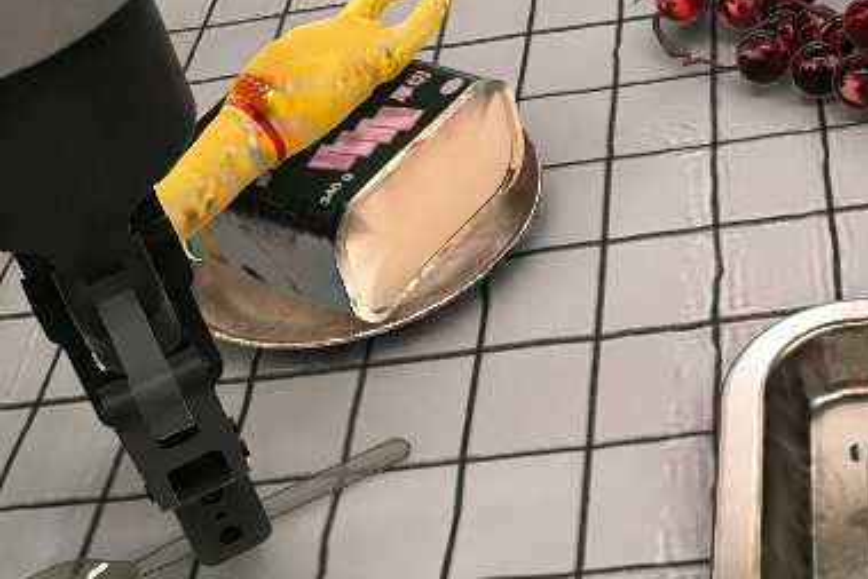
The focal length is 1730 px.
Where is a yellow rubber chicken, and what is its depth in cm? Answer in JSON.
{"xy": [298, 78], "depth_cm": 56.2}
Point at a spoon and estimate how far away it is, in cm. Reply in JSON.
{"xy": [392, 449], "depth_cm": 52.0}
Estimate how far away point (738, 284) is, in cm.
55.0
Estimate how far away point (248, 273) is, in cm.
59.3
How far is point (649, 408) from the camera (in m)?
0.513
